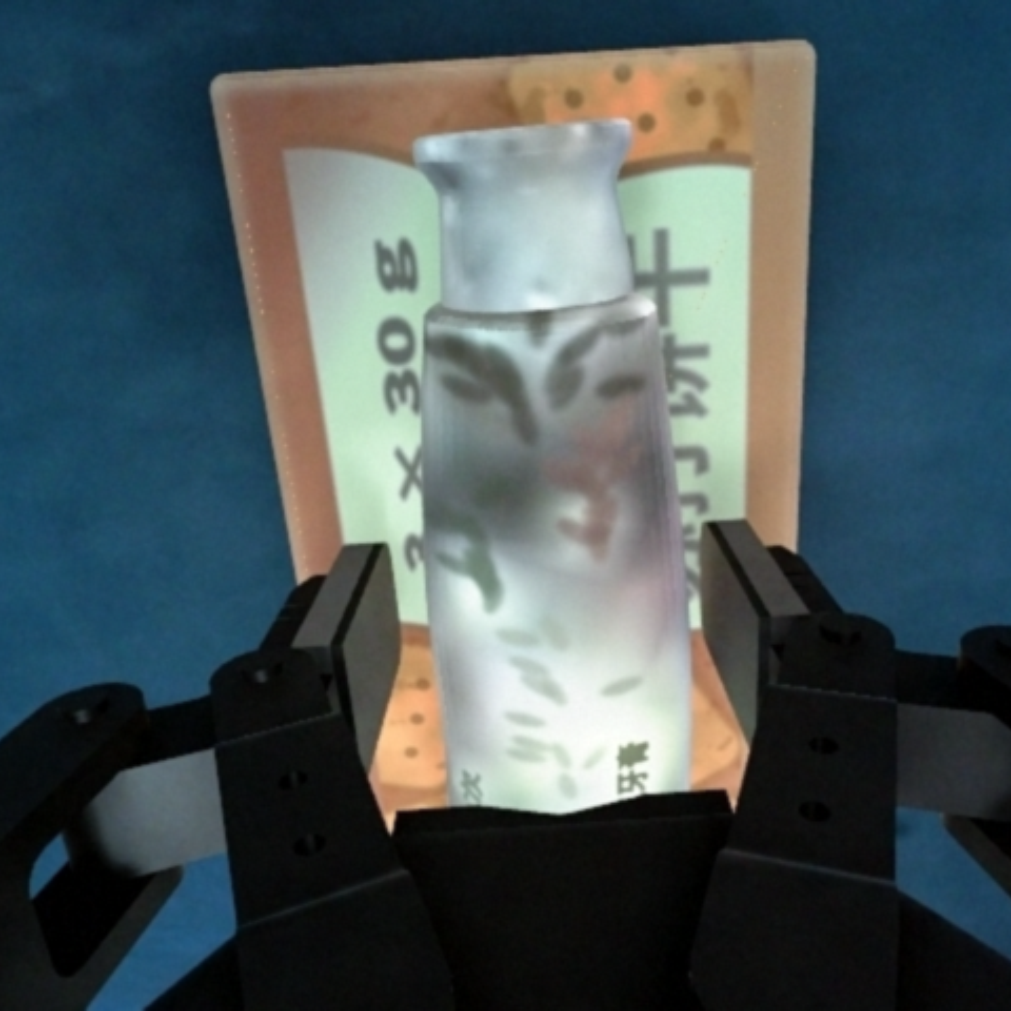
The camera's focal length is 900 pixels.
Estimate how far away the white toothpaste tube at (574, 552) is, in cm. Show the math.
Physical size ≈ 4.0 cm
Edge pixels: (423, 562), (684, 545)
Apparent size = sqrt((684 - 423)^2 + (562 - 545)^2) = 262 px
Distance = focal length * physical size / apparent size = 900 * 4.0 / 262 = 13.7 cm
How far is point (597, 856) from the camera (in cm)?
7.6
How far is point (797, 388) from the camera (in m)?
0.149
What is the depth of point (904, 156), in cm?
17.4
